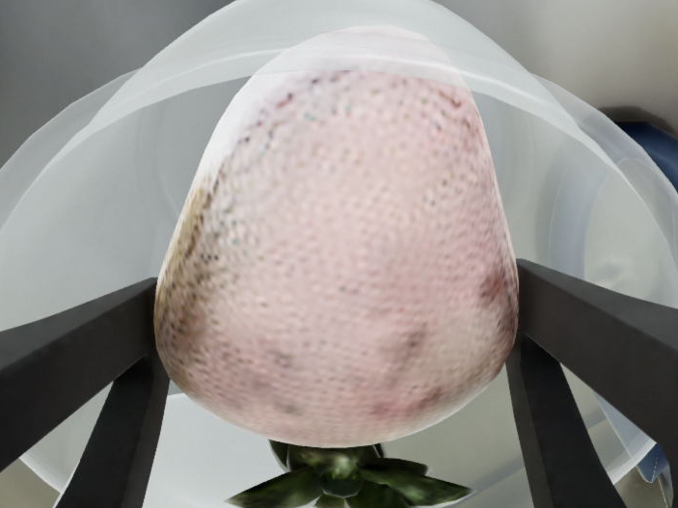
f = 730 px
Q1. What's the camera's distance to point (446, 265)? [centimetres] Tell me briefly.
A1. Its depth is about 9.3 centimetres.

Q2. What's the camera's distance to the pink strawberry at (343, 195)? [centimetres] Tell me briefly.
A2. Its depth is about 8.7 centimetres.

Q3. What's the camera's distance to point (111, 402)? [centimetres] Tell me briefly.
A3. Its depth is about 11.2 centimetres.

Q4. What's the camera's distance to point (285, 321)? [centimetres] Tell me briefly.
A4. Its depth is about 9.4 centimetres.

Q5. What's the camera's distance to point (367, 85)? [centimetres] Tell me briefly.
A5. Its depth is about 8.7 centimetres.

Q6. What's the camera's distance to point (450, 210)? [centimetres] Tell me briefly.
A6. Its depth is about 9.1 centimetres.

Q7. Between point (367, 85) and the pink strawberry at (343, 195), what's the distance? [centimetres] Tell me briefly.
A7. They're about 1.3 centimetres apart.

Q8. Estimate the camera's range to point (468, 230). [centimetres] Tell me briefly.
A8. The depth is 9.4 centimetres.

